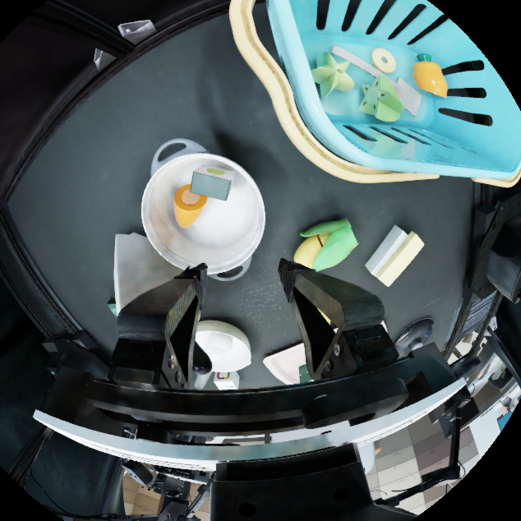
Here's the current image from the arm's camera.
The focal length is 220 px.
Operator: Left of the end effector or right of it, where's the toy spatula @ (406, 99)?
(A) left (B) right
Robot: B
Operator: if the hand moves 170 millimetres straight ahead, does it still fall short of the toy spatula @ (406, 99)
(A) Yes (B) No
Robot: B
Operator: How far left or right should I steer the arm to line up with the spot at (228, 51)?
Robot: 7 millimetres to the left
